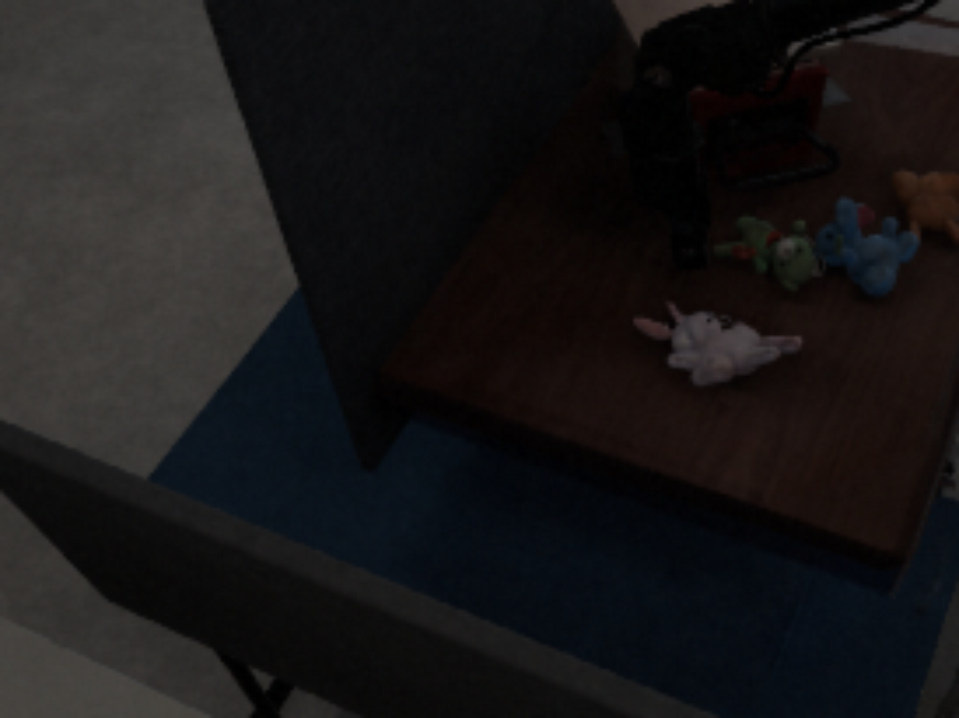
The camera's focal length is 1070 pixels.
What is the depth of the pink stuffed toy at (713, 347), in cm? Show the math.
Real size ≈ 5.4 cm
Edges: (704, 385), (722, 315)
Size in pixels = √((722 - 704)² + (385 - 315)²) = 72 px
Distance from the camera = focal length · real size / size in pixels = 1070 · 5.4 / 72 = 80.2 cm
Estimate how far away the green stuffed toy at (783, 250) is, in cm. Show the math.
Real size ≈ 7.9 cm
Edges: (735, 228), (824, 269)
Size in pixels = √((824 - 735)² + (269 - 228)²) = 98 px
Distance from the camera = focal length · real size / size in pixels = 1070 · 7.9 / 98 = 86.3 cm
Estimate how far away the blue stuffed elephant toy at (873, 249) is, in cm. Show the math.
Real size ≈ 6.4 cm
Edges: (829, 220), (899, 267)
Size in pixels = √((899 - 829)² + (267 - 220)²) = 84 px
Distance from the camera = focal length · real size / size in pixels = 1070 · 6.4 / 84 = 81.5 cm
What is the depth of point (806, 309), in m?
0.821
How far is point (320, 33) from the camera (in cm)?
62.3
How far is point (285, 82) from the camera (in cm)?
60.9
